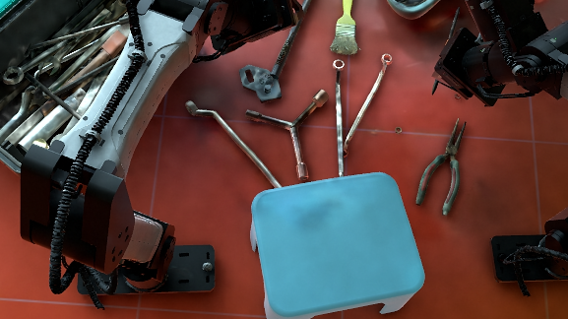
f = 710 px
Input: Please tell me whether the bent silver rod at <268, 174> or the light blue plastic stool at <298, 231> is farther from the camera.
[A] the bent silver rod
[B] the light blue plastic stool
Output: A
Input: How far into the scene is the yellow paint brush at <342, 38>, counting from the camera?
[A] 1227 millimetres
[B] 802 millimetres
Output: A
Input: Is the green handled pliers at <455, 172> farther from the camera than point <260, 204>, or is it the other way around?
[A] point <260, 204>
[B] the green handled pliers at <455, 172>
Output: B
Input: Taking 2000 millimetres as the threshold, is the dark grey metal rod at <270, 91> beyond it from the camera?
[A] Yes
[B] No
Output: B
